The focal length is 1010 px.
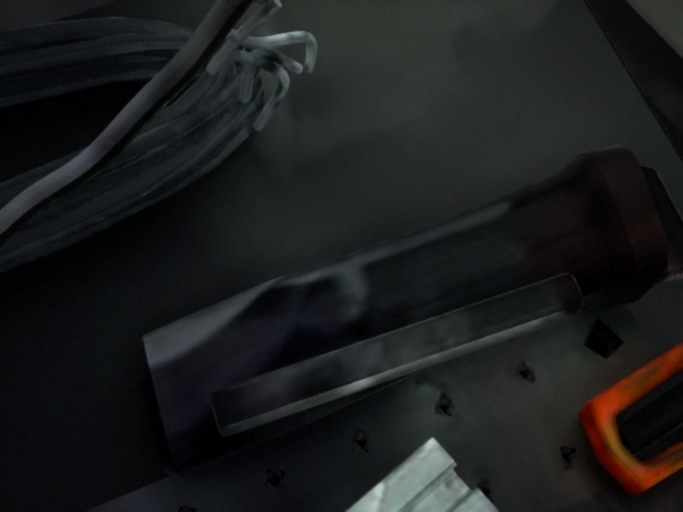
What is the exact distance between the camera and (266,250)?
0.309 m

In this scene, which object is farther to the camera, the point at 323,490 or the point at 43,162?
the point at 43,162

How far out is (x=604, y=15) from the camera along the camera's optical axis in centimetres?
128.2

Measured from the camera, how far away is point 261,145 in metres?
0.322

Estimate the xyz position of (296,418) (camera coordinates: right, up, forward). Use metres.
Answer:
(-0.012, -0.042, 0.259)

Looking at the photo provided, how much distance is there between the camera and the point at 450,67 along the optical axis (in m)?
0.335

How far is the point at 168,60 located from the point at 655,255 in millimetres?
158

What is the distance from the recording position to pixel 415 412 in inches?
10.90

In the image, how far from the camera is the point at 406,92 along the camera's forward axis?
331mm

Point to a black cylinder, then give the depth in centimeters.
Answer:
[267, 387], 24.1 centimeters

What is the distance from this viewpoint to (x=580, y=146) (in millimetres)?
325

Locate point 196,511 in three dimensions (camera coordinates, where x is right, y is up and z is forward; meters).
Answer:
(-0.038, -0.067, 0.265)

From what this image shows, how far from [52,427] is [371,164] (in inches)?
4.93

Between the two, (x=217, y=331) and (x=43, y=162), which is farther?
(x=43, y=162)

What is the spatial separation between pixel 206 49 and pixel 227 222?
11.8 cm

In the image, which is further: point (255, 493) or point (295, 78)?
point (295, 78)

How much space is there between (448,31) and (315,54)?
0.230ft

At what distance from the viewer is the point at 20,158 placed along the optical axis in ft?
1.045
